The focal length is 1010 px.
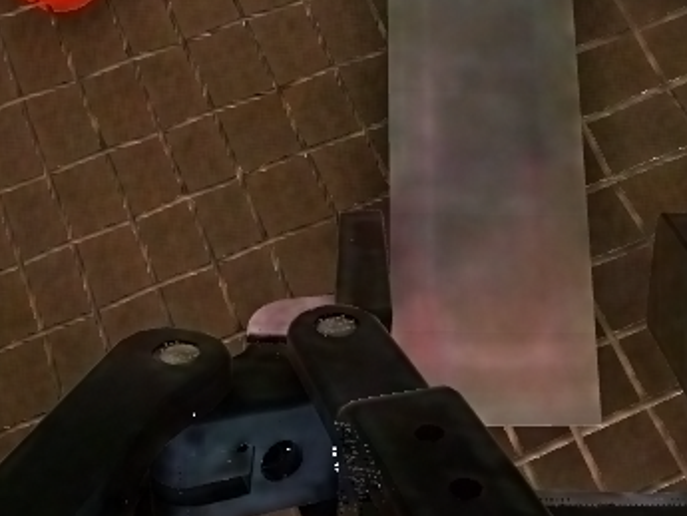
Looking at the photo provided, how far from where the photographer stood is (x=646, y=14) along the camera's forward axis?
0.668 feet

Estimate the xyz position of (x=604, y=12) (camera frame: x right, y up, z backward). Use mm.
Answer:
(54, 51, -203)

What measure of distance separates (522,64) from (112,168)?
0.08m

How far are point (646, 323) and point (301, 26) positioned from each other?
0.289ft

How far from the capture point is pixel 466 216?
175 millimetres

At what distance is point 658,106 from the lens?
198mm

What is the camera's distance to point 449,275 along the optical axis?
0.17m

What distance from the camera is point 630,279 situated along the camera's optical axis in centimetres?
18.9

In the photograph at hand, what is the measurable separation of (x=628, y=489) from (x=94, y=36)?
0.432ft

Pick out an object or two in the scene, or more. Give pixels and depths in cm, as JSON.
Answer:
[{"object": "grey rectangular strip", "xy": [470, 72], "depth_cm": 18.3}]

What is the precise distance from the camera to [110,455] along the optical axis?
10.0 cm

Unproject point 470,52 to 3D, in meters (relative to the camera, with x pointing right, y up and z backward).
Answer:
(0.024, 0.038, -0.184)

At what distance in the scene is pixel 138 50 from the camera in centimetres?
19.9

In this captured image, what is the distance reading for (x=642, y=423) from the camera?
0.598ft

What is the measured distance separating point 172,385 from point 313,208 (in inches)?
3.32
